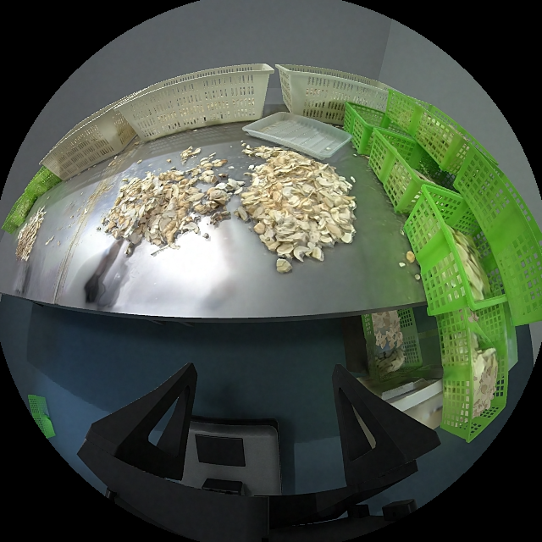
Prompt: is the clear plastic tray seen at (297,129) behind the green basket seen at (415,156) depth-wise
Answer yes or no.
Response: Yes

Prompt: Tell me whether the point at (149,309) is closer to the camera than the cream crate seen at (107,128). Answer yes or no.
Response: Yes

Prompt: Tell me how far into the scene the point at (412,395) sits, measured from the camera. Report lengths in inches.
Response: 10.5

Prompt: Which one is more in the foreground, the point at (171,271) or the point at (334,169)?
Response: point at (171,271)

Prompt: i need the depth for the point at (91,281)
Report lengths in inches.
Response: 10.4

